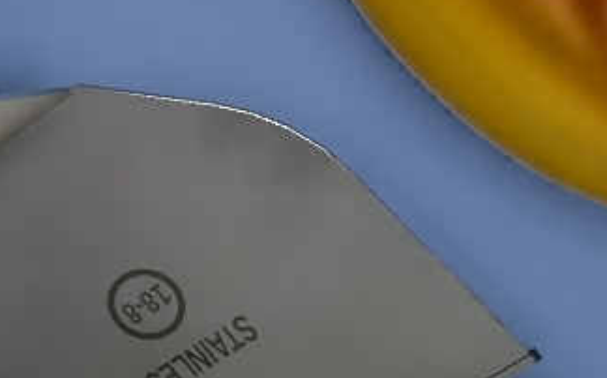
The picture puts the silver spatula at column 302, row 285 at a depth of 22 cm.
Seen from the camera, point column 482, row 128 lies at a depth of 20 cm.
The distance from the camera to point column 51, row 176 is 22 cm.
Point column 270, row 8 has a depth from the camera of 21 cm.
The depth of point column 223, row 49 is 21 cm.
The real-world distance between the silver spatula at column 302, row 285 and point column 90, row 240 is approximately 3 cm.
